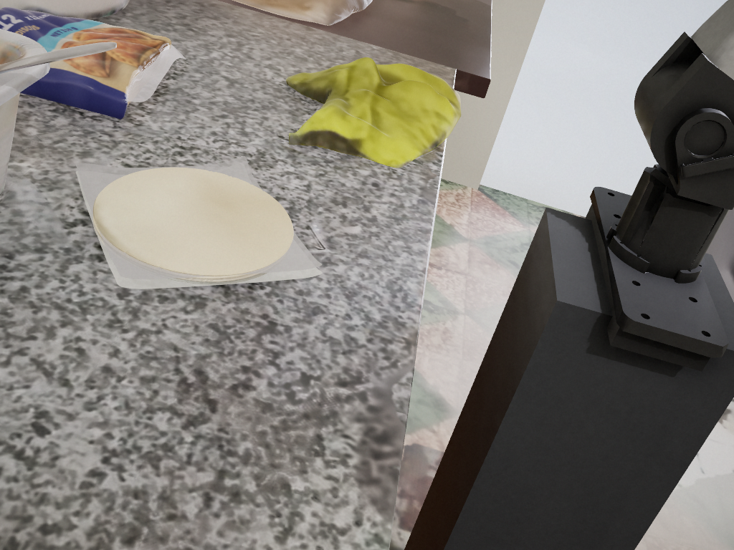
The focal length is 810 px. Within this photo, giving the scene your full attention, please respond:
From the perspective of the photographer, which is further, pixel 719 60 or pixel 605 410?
pixel 605 410

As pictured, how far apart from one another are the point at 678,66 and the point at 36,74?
0.39 metres

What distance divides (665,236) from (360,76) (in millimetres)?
297

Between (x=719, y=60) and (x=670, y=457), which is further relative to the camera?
(x=670, y=457)

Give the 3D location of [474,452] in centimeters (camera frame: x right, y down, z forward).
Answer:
(8.8, 14.5, 66.1)

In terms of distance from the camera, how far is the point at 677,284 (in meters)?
0.56

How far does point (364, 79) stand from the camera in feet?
2.31

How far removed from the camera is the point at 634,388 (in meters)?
0.57

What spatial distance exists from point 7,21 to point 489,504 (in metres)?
0.52

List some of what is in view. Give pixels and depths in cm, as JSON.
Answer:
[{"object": "cream dough disc", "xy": [199, 214], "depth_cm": 49.6}, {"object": "metal spoon", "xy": [80, 51], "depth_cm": 38.0}, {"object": "yellow-green cloth", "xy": [399, 102], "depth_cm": 69.7}]

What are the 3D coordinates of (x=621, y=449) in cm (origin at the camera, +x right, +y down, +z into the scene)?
(18.6, 12.8, 59.6)

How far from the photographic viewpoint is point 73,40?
632mm

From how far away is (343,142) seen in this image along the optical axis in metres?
0.64

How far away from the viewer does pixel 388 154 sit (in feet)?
2.14

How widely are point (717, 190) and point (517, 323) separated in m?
0.19

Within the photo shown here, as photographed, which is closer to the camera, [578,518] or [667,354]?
[667,354]

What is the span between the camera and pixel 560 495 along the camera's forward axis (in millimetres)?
627

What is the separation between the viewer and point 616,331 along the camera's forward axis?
0.52 m
